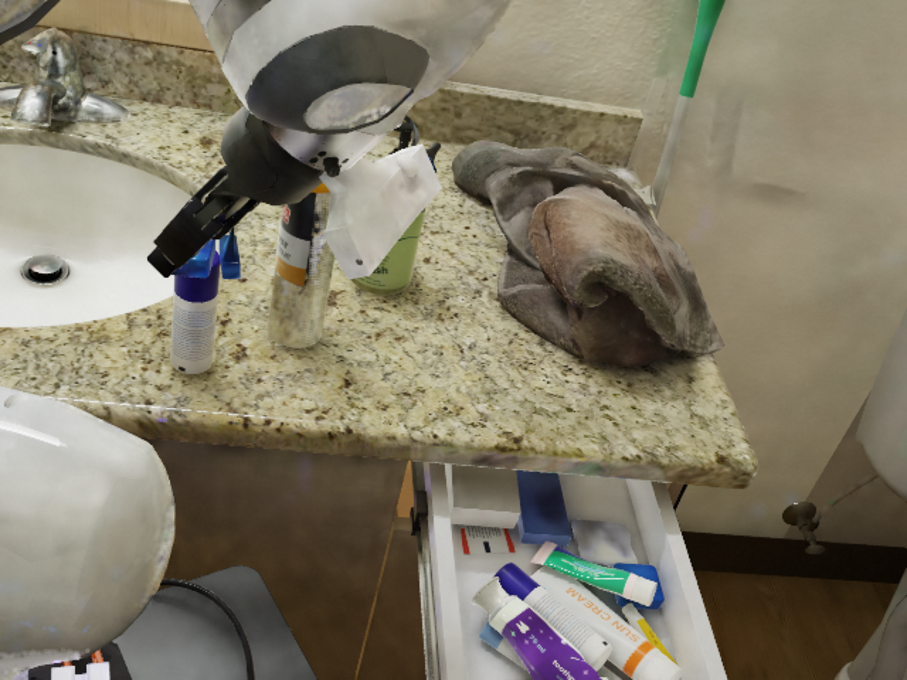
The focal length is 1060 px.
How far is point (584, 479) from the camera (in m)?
1.130
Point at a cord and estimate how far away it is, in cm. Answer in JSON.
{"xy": [209, 595], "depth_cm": 88.8}
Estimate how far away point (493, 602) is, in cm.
92.9
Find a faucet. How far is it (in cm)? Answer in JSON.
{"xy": [82, 106], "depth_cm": 124.7}
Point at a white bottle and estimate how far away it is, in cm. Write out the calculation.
Position in the image: (567, 621)
Edge pixels: (500, 568), (606, 660)
Size in pixels = √((606 − 500)² + (660 − 568)²) = 140 px
Real size ≈ 12.2 cm
Depth = focal length × real size / size in pixels = 1060 × 12.2 / 140 = 92.4 cm
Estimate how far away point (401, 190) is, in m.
0.750
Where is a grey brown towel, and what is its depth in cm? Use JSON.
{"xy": [615, 251], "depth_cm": 103.5}
